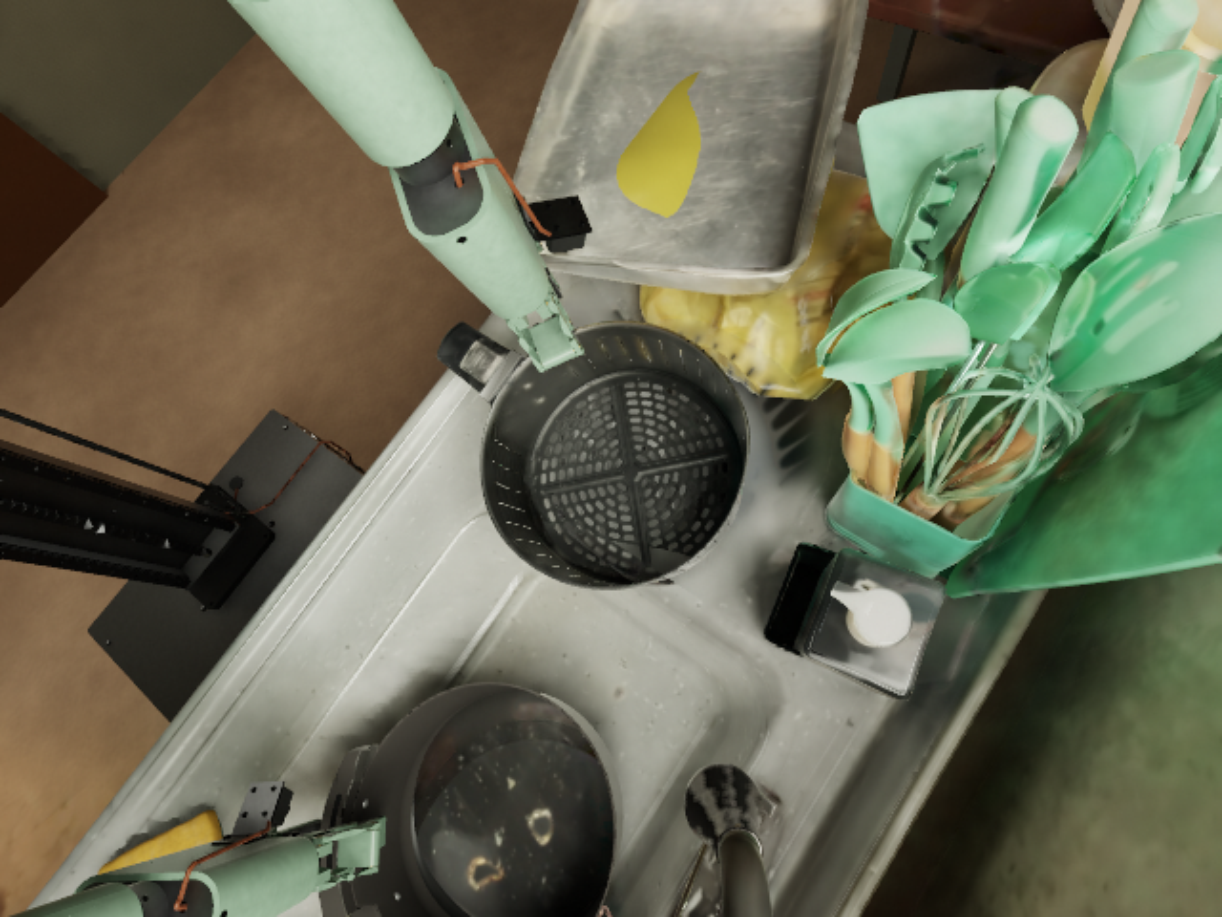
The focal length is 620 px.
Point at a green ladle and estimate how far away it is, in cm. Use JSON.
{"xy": [869, 348], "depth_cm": 27.3}
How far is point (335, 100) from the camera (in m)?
0.236
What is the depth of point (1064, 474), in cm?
40.6
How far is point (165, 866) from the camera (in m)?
0.369
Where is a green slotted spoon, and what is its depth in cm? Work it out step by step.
Location: (1119, 323)
Endpoints: (1112, 248), (1163, 370)
Span in pixels = √((1163 - 1112)² + (370 - 248)²) = 132 px
Physical span ≈ 5.7 cm
Distance = focal length · physical span / span in pixels = 620 · 5.7 / 132 = 26.8 cm
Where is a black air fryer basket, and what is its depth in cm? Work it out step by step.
Location: (489, 369)
Endpoints: (479, 455), (747, 455)
Span in pixels = 747 - 479 = 268 px
Physical span ≈ 24.0 cm
Distance = focal length · physical span / span in pixels = 620 · 24.0 / 268 = 55.5 cm
